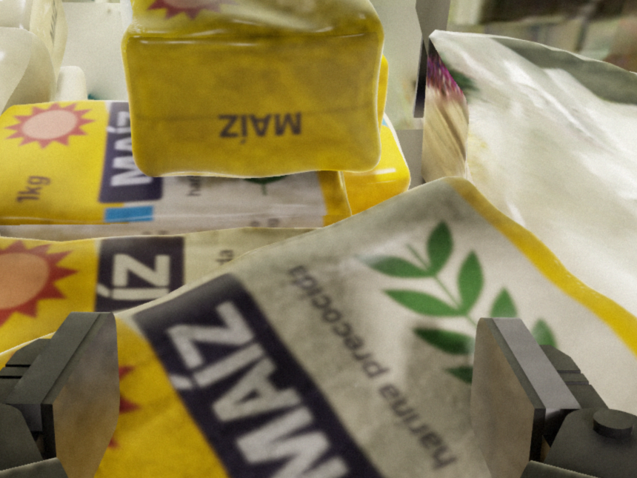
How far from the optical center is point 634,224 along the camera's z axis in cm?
38.5

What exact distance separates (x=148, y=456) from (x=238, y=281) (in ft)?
0.165

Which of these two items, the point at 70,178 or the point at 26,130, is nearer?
the point at 70,178

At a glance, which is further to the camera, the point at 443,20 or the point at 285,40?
the point at 443,20

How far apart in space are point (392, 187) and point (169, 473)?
0.312m

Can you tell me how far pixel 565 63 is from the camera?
0.518 metres

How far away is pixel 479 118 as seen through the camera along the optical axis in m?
0.461

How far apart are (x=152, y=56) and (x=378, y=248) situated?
131mm

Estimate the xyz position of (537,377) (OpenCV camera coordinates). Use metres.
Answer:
(0.032, 0.020, 0.123)

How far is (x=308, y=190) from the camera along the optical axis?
0.345 meters

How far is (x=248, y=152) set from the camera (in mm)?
326

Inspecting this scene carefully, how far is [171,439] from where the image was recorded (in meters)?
0.169

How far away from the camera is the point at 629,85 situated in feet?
1.630

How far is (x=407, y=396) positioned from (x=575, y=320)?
0.150 feet

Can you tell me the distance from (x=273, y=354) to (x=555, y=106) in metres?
0.331

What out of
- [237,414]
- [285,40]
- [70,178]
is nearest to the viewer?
[237,414]

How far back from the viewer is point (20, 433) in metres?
0.103

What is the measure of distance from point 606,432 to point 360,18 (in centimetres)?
23.1

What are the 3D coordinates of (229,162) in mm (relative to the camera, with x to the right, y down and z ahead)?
(-35, -30, 329)

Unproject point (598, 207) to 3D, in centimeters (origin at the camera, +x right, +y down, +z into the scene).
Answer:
(13.1, -1.5, 39.2)

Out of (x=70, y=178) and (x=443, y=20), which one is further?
(x=443, y=20)

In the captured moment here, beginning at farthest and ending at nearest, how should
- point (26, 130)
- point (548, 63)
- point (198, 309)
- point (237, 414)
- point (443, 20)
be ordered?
1. point (443, 20)
2. point (548, 63)
3. point (26, 130)
4. point (198, 309)
5. point (237, 414)

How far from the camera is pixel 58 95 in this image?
0.516 m
